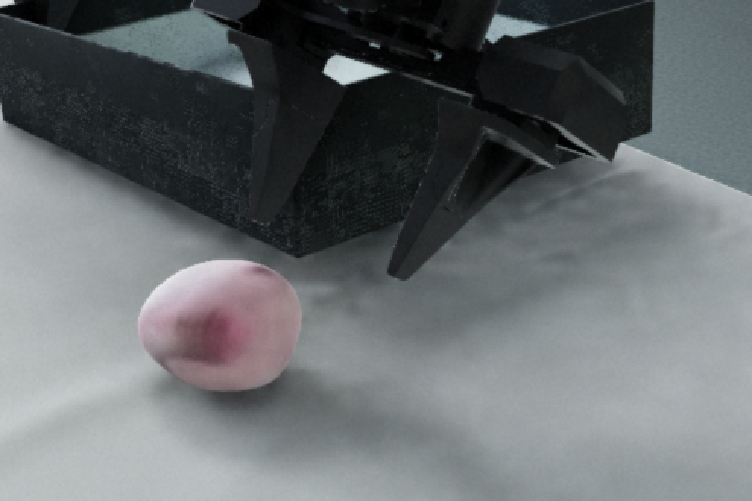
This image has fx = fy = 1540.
Operator: Please work out how wide the pink egg is.
[1] 4 centimeters
[2] 7 centimeters
[3] 1 centimeter
[4] 2 centimeters
Robot: 2
Operator: Give the depth of the pink egg relative to the camera.
[1] 61 centimeters
[2] 117 centimeters
Robot: 1
